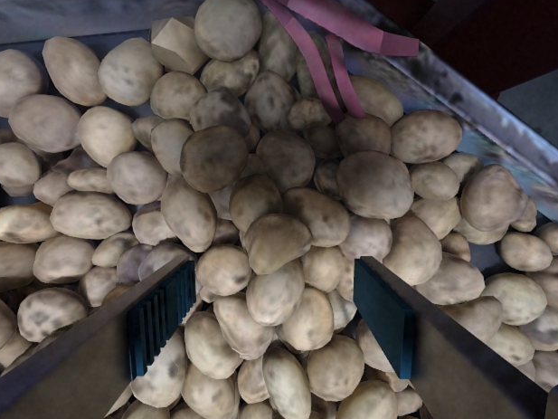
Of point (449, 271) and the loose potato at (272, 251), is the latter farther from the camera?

Nope.

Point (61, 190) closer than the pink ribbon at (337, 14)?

Nope.

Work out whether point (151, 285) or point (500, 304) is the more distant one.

Point (500, 304).

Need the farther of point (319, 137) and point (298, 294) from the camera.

Point (319, 137).

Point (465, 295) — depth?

192mm.

